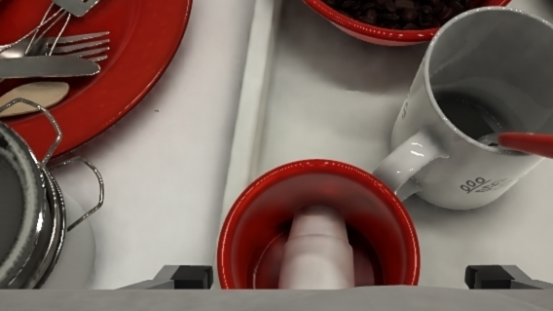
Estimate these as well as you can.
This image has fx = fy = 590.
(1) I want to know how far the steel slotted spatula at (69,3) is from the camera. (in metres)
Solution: Maybe 0.409m.
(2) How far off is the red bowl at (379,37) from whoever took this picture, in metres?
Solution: I'd estimate 0.338m.
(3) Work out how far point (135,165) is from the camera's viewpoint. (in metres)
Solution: 0.377m, roughly.
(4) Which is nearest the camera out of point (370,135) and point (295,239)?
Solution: It's point (295,239).
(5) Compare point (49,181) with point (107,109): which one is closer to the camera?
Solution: The nearer one is point (49,181).
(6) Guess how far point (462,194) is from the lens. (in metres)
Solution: Maybe 0.327m.
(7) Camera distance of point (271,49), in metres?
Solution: Somewhere near 0.382m.
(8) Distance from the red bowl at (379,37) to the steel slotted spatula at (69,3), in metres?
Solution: I'd say 0.211m.
